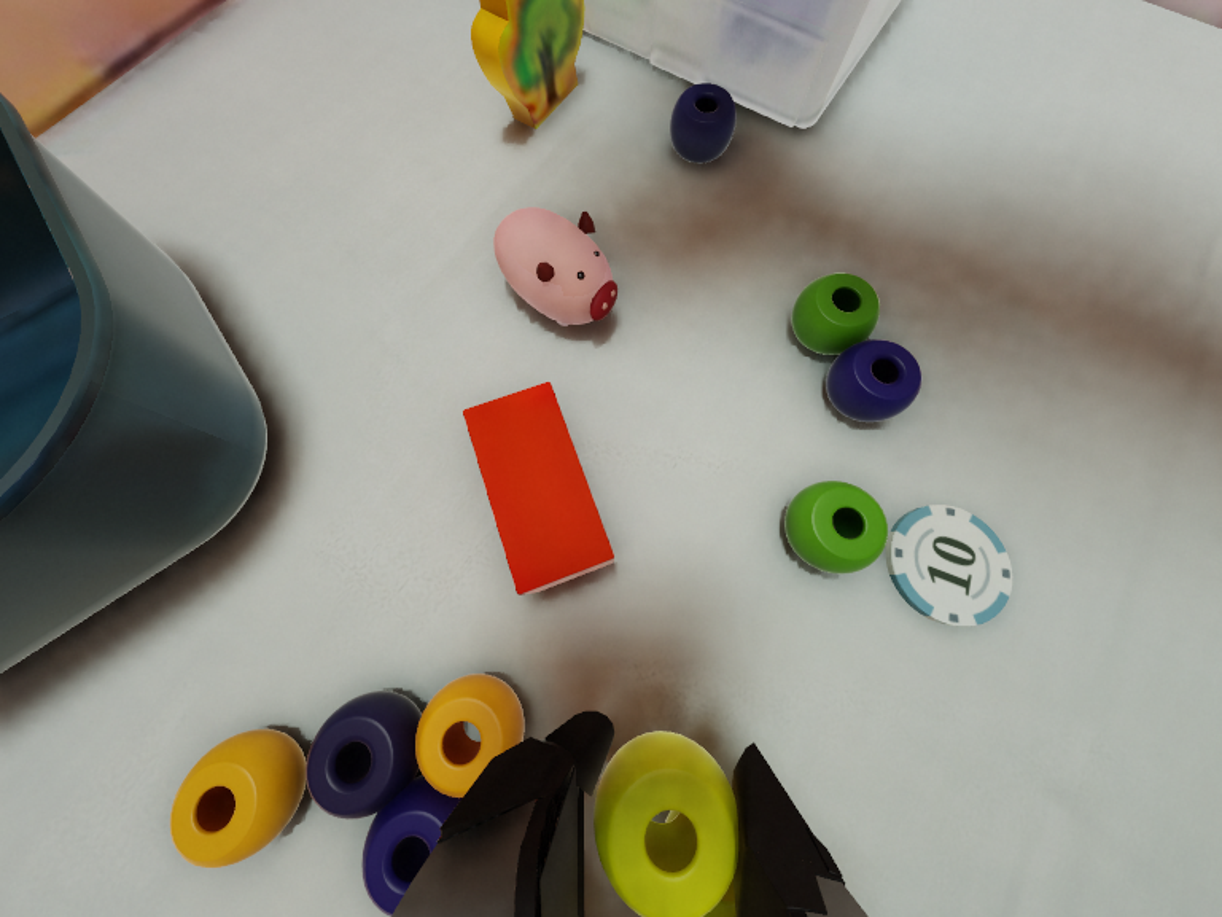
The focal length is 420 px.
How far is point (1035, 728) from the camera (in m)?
0.136
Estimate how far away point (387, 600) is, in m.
0.146
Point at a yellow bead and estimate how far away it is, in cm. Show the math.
Pixel: (694, 873)
Opposite edges: (593, 823), (737, 823)
Apparent span = 737 − 593 = 144 px
True span ≈ 2.9 cm
Depth = focal length × true span / apparent span = 420 × 2.9 / 144 = 8.5 cm
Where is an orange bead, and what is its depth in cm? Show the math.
Pixel: (241, 788)
Opposite edges: (199, 759), (276, 837)
Apparent span = √((276 − 199)² + (837 − 759)²) = 110 px
True span ≈ 3.1 cm
Depth = focal length × true span / apparent span = 420 × 3.1 / 110 = 11.8 cm
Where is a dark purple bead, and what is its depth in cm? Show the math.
Pixel: (366, 758)
Opposite edges: (329, 717), (402, 791)
Apparent span = √((402 − 329)² + (791 − 717)²) = 104 px
True span ≈ 2.9 cm
Depth = focal length × true span / apparent span = 420 × 2.9 / 104 = 11.7 cm
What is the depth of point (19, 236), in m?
0.161
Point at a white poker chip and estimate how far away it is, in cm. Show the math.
Pixel: (957, 588)
Opposite edges: (886, 565), (1010, 565)
Apparent span = 1010 − 886 = 124 px
True span ≈ 4.2 cm
Depth = focal length × true span / apparent span = 420 × 4.2 / 124 = 14.2 cm
